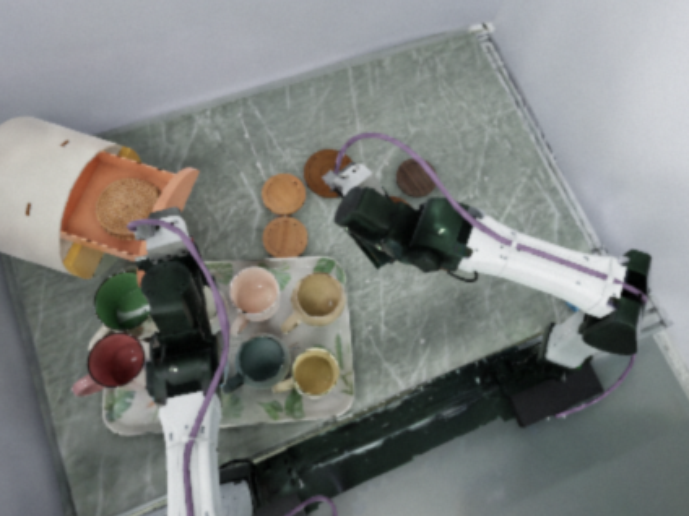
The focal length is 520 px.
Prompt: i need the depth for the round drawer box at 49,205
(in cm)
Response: 79.0

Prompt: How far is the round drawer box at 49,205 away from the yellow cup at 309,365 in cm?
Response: 50.9

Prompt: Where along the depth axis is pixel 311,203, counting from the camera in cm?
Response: 109.1

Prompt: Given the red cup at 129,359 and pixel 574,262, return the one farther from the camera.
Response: red cup at 129,359

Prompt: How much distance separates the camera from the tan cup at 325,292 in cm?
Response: 102.2

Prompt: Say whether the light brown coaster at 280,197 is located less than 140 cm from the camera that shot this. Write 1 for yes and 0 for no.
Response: 1

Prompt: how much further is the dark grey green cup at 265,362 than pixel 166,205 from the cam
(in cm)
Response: 17.6

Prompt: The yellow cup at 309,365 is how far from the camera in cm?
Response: 98.2

